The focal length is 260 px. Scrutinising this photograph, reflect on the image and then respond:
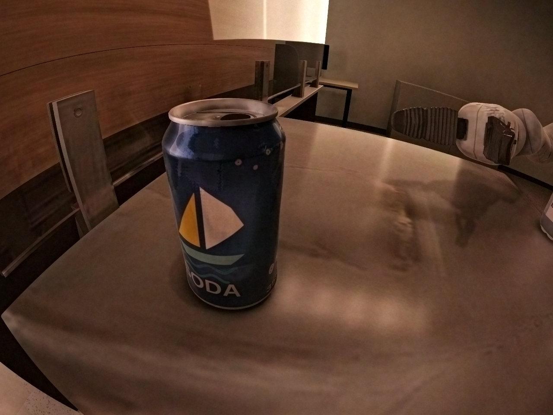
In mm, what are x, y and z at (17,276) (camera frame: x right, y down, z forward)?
(-663, 176, 409)

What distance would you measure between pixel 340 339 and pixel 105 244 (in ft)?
0.679

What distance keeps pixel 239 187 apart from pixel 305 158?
0.281m

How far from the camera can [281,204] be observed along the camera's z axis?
0.889 feet

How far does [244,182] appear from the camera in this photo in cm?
11.1

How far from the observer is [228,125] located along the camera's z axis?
99 mm

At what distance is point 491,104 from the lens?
0.232 m

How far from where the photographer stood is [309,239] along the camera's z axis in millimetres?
227

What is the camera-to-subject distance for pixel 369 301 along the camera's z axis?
0.172 meters

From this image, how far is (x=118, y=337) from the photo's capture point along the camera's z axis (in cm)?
13.0

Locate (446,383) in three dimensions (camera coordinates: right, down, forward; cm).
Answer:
(10.8, 11.2, 11.2)

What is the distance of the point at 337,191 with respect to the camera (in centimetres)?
30.3

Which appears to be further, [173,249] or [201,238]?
[173,249]

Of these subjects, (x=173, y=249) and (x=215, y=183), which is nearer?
(x=215, y=183)

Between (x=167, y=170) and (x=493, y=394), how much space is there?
24.5 cm

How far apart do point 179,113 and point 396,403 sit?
20.0 centimetres
